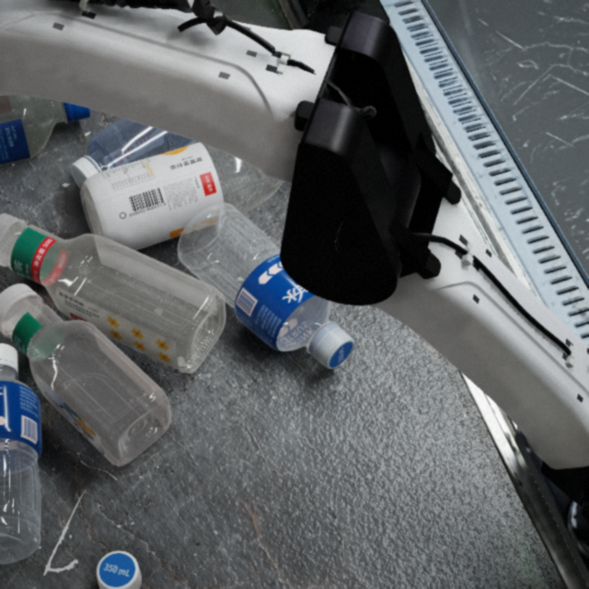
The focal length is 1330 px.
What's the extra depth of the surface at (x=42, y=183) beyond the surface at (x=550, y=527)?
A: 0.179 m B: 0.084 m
A
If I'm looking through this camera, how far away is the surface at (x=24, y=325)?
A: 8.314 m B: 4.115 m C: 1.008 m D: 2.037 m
C
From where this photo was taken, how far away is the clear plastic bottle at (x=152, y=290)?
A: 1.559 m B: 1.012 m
B
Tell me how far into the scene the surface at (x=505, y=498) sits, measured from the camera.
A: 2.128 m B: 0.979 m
B
